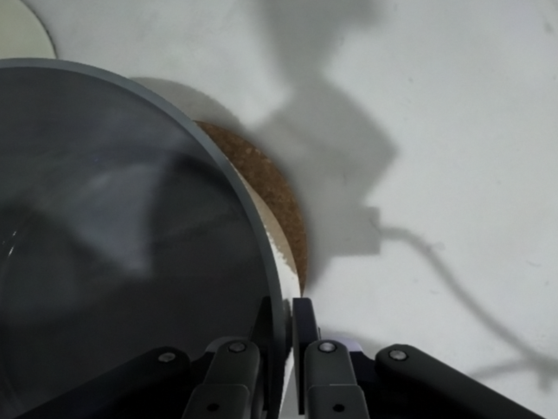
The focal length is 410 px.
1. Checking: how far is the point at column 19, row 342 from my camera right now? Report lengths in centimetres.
24.9cm.
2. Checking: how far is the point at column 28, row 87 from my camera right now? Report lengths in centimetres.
16.8cm.
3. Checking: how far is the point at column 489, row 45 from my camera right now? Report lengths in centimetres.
27.3cm.
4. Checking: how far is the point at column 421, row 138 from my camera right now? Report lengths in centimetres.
27.1cm.
